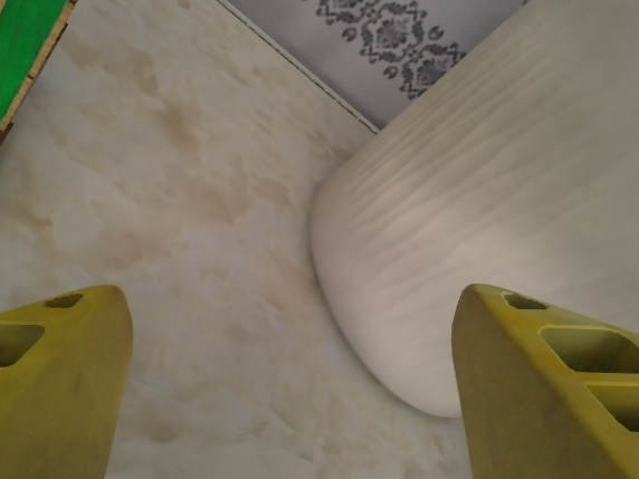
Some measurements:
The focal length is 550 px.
- What's the camera's distance to pixel 528,203?
(A) 193mm (B) 410mm (C) 596mm (D) 281mm
- D
- From the camera's point of view, is pixel 96,335 or pixel 123,219 farther away?
(A) pixel 123,219 (B) pixel 96,335
- A
- Please tell me the depth of pixel 108,447 as seen from the camera.
(A) 90mm (B) 63mm
- A
- What distance separates pixel 485,142 from the camera?
(A) 167mm (B) 529mm (C) 297mm
- C
- How far is pixel 487,58 from me, looking through this camera?
(A) 216mm (B) 321mm (C) 145mm
- B
- distance from pixel 96,335 to pixel 108,447?
- 22mm
- How far into the scene is pixel 320,149, counting from the camera?
(A) 221mm (B) 474mm (C) 1017mm
- B
